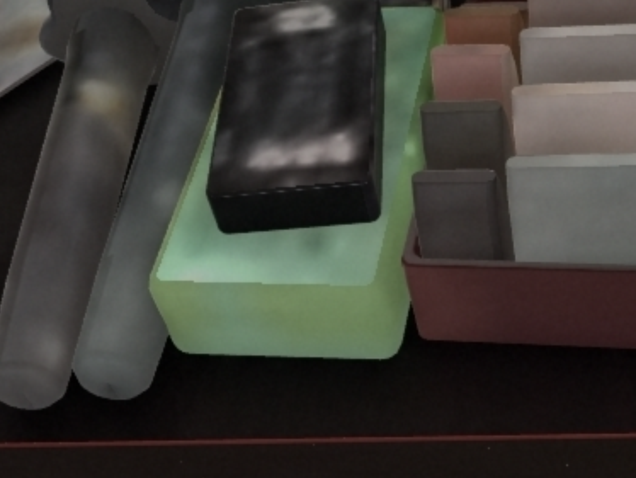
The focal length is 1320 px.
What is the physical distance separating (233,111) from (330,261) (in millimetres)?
71

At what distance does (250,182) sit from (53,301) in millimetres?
85

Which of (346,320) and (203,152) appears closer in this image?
(346,320)

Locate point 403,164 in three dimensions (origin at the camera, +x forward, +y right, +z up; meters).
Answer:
(0.469, 0.031, 0.027)

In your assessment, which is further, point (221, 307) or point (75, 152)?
point (75, 152)

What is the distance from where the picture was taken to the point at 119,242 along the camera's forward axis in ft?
1.570

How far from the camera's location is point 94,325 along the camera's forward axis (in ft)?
1.506

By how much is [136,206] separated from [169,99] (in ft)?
0.176

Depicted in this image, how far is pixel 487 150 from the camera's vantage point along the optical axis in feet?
1.403

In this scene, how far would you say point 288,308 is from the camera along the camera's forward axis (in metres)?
0.445

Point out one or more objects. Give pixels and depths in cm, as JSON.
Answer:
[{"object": "black flat case", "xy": [332, 116], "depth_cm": 46.3}]

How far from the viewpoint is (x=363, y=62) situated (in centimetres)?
48.0

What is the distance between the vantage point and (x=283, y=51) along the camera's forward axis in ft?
1.618

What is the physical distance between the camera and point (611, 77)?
0.431 metres

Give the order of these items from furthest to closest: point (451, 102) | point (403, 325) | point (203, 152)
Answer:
point (203, 152) → point (403, 325) → point (451, 102)

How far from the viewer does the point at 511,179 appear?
15.95 inches

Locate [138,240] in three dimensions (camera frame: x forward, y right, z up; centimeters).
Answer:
(47.7, -6.4, -0.1)
